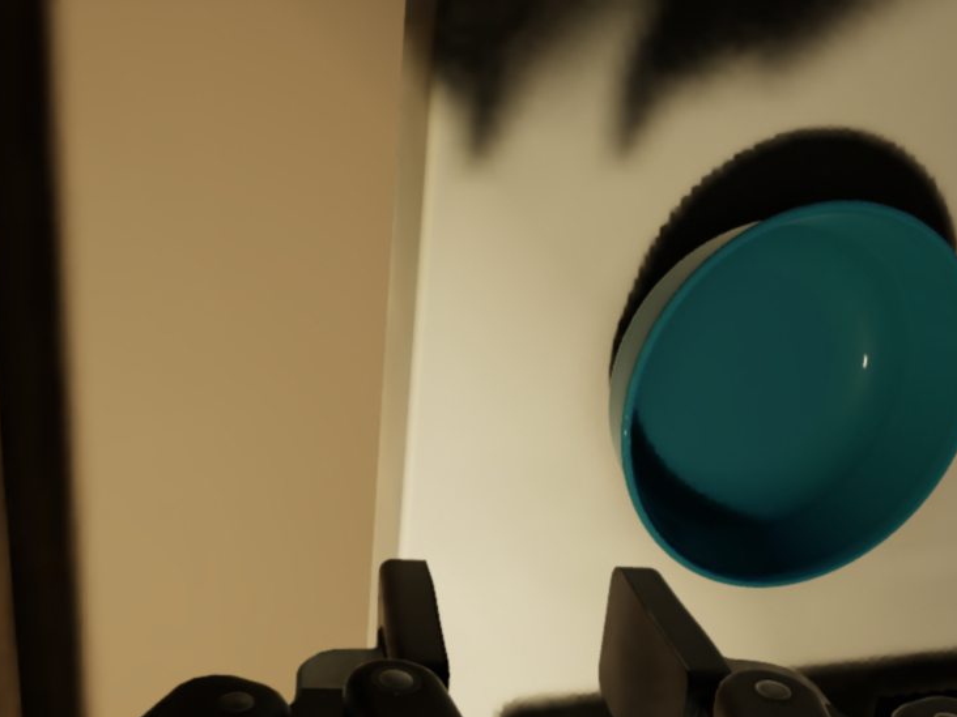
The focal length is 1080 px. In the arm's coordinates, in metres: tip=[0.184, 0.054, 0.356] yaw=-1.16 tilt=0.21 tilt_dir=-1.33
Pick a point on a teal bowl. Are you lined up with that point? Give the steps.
Teal bowl: at (761, 430)
Where the gripper would land: (216, 246)
Offset right in the image ~ 0.152 m
Offset up in the image ~ -0.022 m
Image right, in the arm's axes = (cos(yaw), sin(yaw)) = (cos(-1.16), sin(-1.16)) = (0.399, -0.917)
Image up, in the arm's axes = (-sin(yaw), cos(yaw)) = (0.917, 0.399)
Move = offset right * image right + offset up * image up = 0.152 * (0.399, -0.917) + (-0.022) * (0.917, 0.399) = (0.040, -0.148) m
New position = tip + move = (0.184, 0.054) + (0.040, -0.148) = (0.224, -0.094) m
Length of the move = sqrt(0.040**2 + (-0.148)**2) = 0.153 m
Lined up (within 0.02 m)? 0.153 >= 0.02, so no
